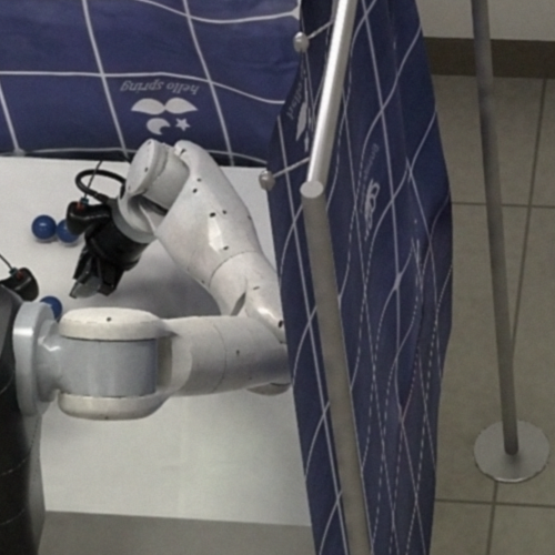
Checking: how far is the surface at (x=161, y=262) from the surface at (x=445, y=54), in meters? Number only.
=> 1.28
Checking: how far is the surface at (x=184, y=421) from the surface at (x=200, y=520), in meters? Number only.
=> 0.16
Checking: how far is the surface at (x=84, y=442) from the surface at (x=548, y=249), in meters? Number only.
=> 1.32
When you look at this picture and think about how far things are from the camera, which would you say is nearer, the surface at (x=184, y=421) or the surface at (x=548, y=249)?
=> surface at (x=184, y=421)
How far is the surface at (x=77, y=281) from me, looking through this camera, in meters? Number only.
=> 4.45
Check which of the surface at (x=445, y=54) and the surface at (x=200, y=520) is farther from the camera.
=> surface at (x=445, y=54)
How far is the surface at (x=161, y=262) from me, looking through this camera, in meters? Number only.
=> 4.58
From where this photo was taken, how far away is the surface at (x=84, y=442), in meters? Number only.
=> 4.39
